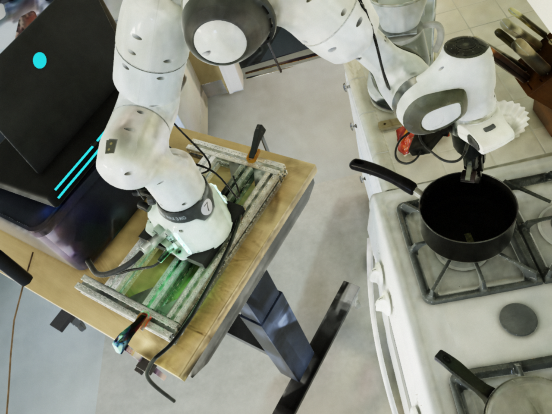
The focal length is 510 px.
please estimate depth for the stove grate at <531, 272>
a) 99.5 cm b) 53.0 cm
a) 99.5 cm

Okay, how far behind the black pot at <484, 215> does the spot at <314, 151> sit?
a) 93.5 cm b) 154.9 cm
b) 154.9 cm

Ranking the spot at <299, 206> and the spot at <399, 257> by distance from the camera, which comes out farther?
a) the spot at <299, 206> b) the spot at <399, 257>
a) the spot at <299, 206>

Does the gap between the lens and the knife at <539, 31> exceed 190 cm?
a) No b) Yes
a) No

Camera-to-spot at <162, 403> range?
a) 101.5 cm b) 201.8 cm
b) 201.8 cm

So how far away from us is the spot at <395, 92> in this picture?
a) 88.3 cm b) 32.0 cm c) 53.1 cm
a) 88.3 cm

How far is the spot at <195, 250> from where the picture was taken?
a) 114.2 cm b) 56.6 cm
a) 114.2 cm

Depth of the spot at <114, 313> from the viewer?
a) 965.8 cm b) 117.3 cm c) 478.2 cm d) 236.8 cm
b) 117.3 cm

